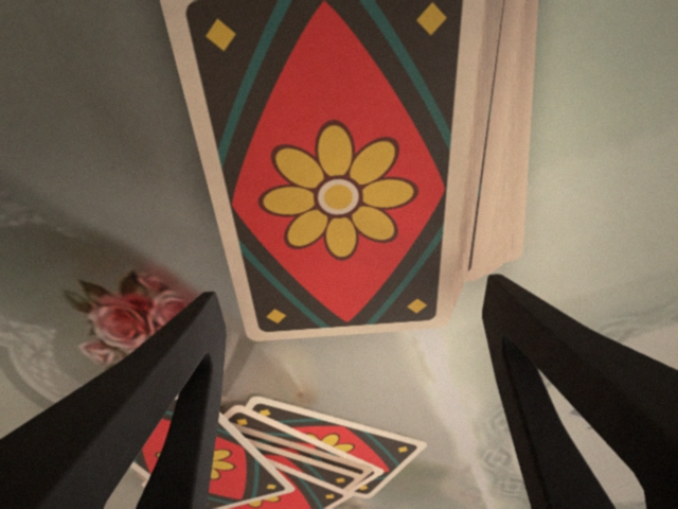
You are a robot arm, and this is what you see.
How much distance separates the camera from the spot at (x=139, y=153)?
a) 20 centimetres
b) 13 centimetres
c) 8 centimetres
b) 13 centimetres
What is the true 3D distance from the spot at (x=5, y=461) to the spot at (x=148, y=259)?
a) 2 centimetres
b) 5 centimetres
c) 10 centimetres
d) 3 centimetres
c) 10 centimetres
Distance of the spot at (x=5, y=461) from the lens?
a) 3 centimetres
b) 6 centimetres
b) 6 centimetres
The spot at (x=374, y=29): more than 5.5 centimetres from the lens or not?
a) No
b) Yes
b) Yes
